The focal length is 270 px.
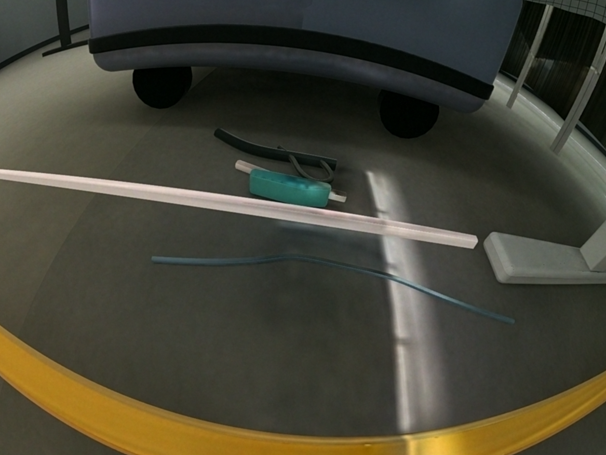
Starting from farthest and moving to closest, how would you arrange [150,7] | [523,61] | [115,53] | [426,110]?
[523,61] → [426,110] → [115,53] → [150,7]

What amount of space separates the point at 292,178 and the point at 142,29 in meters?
0.34

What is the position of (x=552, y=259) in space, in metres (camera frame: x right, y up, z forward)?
(0.375, -0.048, 0.283)

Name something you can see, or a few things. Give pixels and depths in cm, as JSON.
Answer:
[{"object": "teal rounded block", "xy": [300, 189], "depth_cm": 29.5}]

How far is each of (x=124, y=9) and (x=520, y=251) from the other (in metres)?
0.67

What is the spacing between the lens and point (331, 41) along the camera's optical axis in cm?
30.9

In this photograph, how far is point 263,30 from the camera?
0.30m

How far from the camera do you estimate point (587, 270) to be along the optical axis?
28.1 centimetres

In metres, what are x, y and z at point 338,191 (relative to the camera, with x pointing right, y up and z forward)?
(0.041, 0.041, 0.310)

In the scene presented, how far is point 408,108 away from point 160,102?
0.47 meters

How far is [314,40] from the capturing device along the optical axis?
1.015ft

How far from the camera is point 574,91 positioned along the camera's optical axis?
2.125ft

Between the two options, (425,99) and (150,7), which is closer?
(150,7)

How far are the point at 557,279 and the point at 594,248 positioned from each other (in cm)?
13.7

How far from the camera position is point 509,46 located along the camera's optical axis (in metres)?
0.97

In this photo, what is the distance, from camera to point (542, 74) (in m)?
0.85

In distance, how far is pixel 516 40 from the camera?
918mm

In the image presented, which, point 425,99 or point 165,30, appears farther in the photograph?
point 425,99
